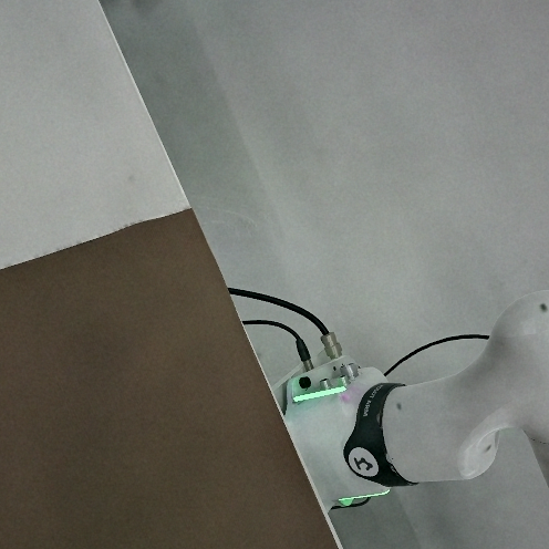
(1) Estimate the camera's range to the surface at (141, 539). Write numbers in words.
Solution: Four hundred fifty-nine millimetres
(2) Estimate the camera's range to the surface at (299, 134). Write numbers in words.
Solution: One thousand one hundred ninety-five millimetres
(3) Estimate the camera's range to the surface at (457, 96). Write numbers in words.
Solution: One thousand millimetres
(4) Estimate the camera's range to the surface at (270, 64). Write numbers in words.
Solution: One thousand one hundred eighty-five millimetres
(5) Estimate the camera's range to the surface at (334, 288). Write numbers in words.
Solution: One thousand two hundred fifty-six millimetres
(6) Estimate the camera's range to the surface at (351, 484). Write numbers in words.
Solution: Seven hundred nine millimetres
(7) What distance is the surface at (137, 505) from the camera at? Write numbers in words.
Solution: Four hundred sixty-five millimetres
